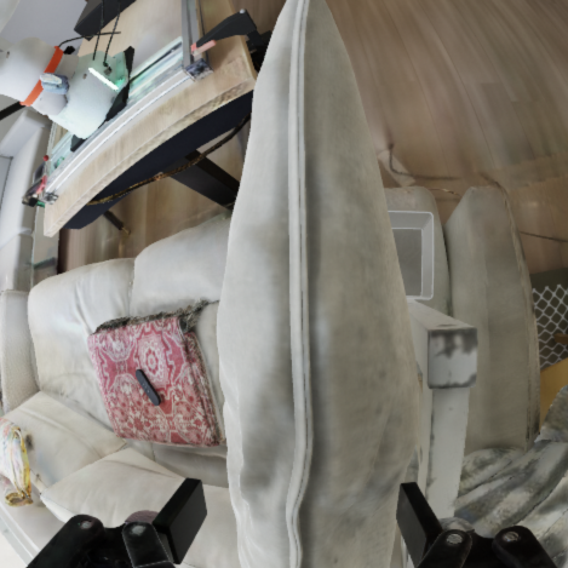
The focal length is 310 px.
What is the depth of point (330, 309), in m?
0.102
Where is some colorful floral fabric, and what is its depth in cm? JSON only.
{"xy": [15, 464], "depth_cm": 52.6}
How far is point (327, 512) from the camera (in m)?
0.096
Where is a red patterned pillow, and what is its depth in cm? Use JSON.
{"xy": [150, 345], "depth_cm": 69.6}
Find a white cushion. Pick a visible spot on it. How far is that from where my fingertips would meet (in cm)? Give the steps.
Where the fingertips would meet: at (300, 488), depth ≈ 12.3 cm
White cushion: at (310, 388), depth ≈ 9.7 cm
Ahead = object depth − fingertip depth = 9.7 − 12.3 = -2.6 cm
Right of the fingertips ≈ 0.5 cm
Down from the fingertips ≈ -6.1 cm
Total distance = √(ahead² + right² + down²) = √((-2.6)² + 0.5² + (-6.1)²) = 6.6 cm
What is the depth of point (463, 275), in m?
0.545
